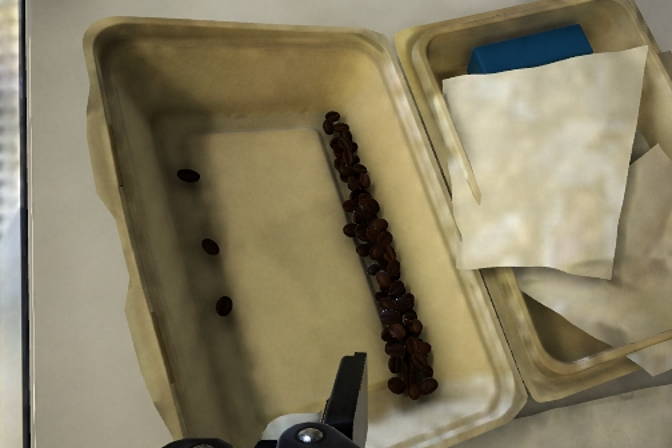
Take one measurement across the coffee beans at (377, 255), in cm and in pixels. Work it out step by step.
Real size ≈ 2.0 cm
Endpoints: (370, 241), (386, 271)
Size in pixels = √((386 − 370)² + (271 − 241)²) = 34 px
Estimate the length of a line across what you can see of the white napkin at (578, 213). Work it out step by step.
Real size ≈ 18.8 cm
Endpoints: (510, 70), (656, 374)
Size in pixels = √((656 − 510)² + (374 − 70)²) = 337 px
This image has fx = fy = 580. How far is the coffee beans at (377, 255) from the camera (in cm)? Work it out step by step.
Distance from the camera = focal length × real size / size in pixels = 580 × 2.0 / 34 = 34.1 cm
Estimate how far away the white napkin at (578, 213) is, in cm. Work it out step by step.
Distance from the camera = focal length × real size / size in pixels = 580 × 18.8 / 337 = 32.4 cm
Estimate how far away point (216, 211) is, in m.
0.31
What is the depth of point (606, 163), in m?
0.32
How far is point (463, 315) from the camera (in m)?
0.31
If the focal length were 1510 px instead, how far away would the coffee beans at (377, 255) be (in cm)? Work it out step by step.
Distance from the camera = focal length × real size / size in pixels = 1510 × 2.0 / 34 = 88.8 cm
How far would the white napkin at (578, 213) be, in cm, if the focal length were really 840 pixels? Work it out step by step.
Distance from the camera = focal length × real size / size in pixels = 840 × 18.8 / 337 = 46.9 cm
